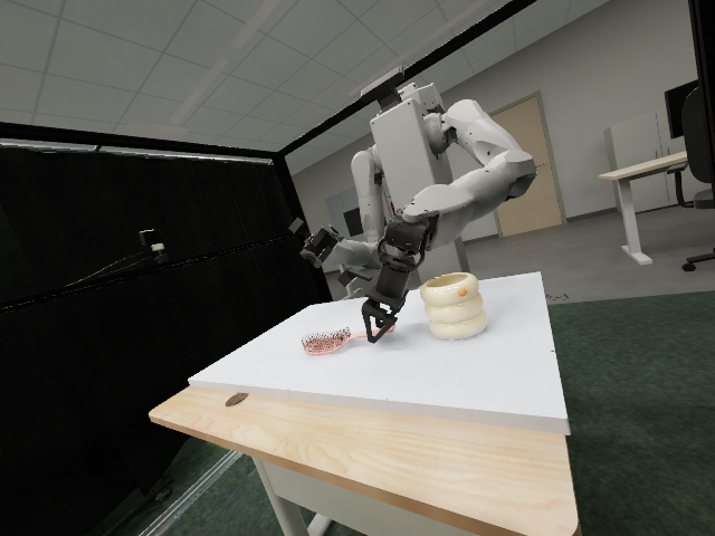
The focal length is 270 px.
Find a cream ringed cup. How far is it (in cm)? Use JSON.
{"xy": [446, 310], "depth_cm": 46.4}
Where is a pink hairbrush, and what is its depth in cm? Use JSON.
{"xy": [323, 348], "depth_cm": 58.1}
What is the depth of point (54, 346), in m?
1.139
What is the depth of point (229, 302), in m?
1.652
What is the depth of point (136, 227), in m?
1.322
